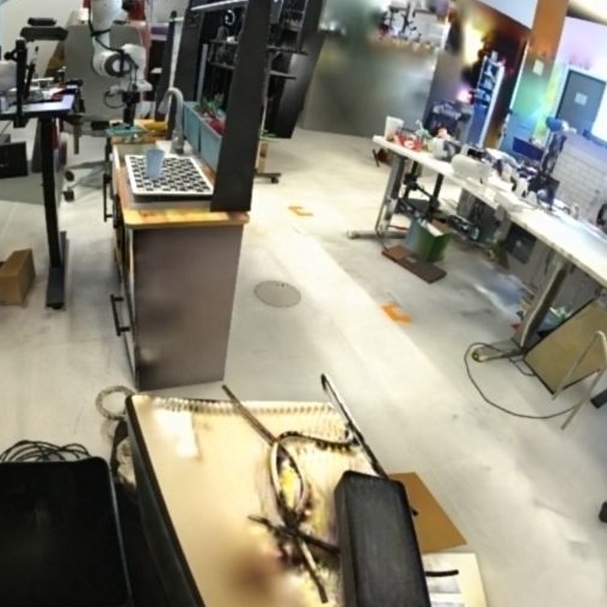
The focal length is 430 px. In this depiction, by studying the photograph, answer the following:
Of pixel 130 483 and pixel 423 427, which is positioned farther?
pixel 423 427

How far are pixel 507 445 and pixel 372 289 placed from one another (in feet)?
3.109

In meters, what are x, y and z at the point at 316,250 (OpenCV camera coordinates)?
(0.066, -0.275, 2.207)

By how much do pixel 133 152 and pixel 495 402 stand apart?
163.9 centimetres

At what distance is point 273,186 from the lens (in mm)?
2912

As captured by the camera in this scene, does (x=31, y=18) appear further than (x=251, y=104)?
Yes

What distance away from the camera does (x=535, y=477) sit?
1215mm

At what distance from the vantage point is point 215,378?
1.296 meters

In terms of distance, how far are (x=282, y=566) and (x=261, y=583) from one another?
0.111 feet

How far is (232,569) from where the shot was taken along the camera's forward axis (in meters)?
0.414

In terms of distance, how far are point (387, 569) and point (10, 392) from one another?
3.835ft

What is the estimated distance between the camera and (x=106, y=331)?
4.519ft

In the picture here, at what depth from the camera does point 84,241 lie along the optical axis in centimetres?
183.8

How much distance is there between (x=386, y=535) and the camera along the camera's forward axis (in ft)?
1.446

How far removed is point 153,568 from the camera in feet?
2.547

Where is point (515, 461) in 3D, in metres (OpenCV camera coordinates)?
(0.726, 0.523, 1.260)

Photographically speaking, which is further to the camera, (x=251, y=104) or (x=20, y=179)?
(x=20, y=179)
